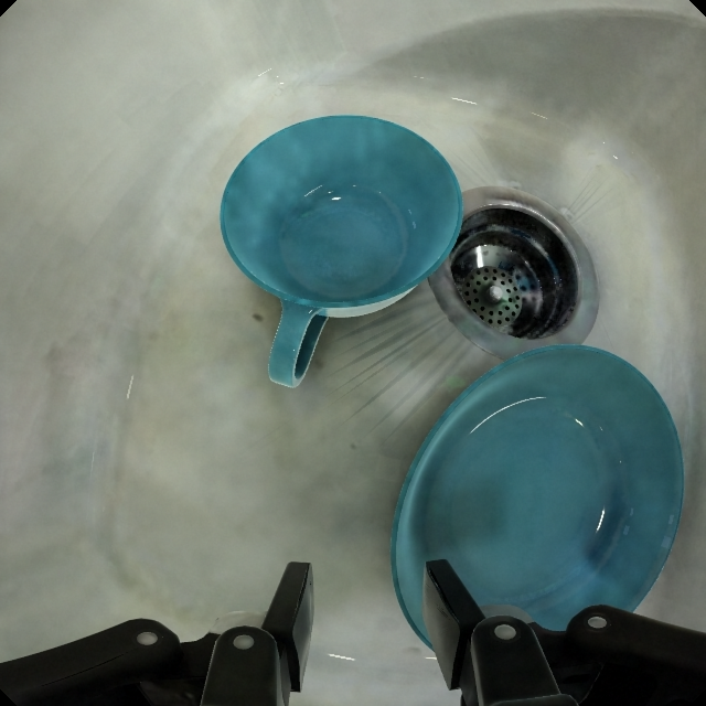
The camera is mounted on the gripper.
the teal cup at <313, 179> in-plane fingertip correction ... Left by 25 mm, then up by 177 mm
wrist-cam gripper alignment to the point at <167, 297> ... Left by 111 mm, then up by 116 mm
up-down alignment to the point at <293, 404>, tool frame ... Up by 58 mm
